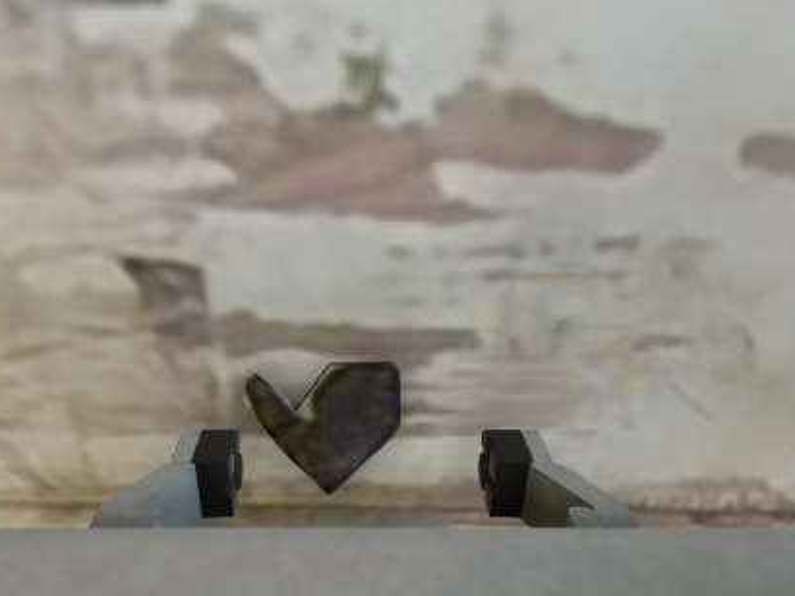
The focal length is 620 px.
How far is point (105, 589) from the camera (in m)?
0.11
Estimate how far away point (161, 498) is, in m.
0.14
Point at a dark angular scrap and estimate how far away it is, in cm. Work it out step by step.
Pixel: (345, 407)
Edges: (265, 429), (399, 429)
Apparent size = 399 - 265 = 134 px
Real size ≈ 4.3 cm
Depth = focal length × real size / apparent size = 620 × 4.3 / 134 = 19.9 cm
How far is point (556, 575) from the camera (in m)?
0.11
